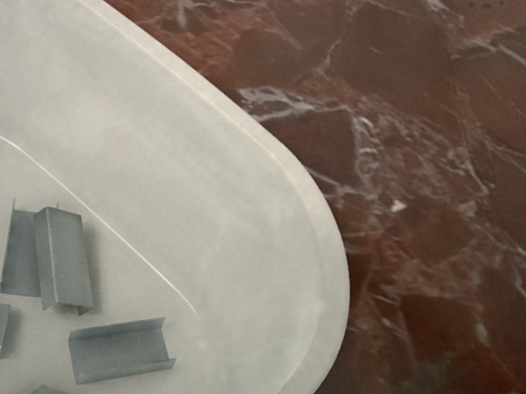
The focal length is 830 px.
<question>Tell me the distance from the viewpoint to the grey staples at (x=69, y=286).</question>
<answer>0.224 m</answer>
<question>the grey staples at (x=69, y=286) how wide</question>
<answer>0.014 m</answer>
